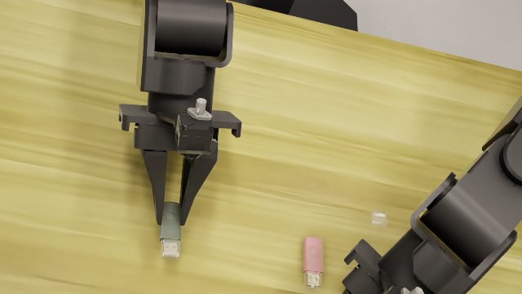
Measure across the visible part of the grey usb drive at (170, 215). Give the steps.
Actual span ≈ 3.6 cm
Endpoints: (170, 201), (170, 239)
Apparent span = 239 − 201 = 38 px
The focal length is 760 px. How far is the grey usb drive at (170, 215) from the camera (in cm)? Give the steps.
Distance from the camera = focal length × actual span / apparent span = 760 × 3.6 / 38 = 72.0 cm
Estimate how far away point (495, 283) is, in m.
0.785
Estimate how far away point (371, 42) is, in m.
0.900
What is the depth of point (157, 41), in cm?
63.0
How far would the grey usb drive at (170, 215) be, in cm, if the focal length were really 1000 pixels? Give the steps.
Distance from the camera = focal length × actual span / apparent span = 1000 × 3.6 / 38 = 94.7 cm
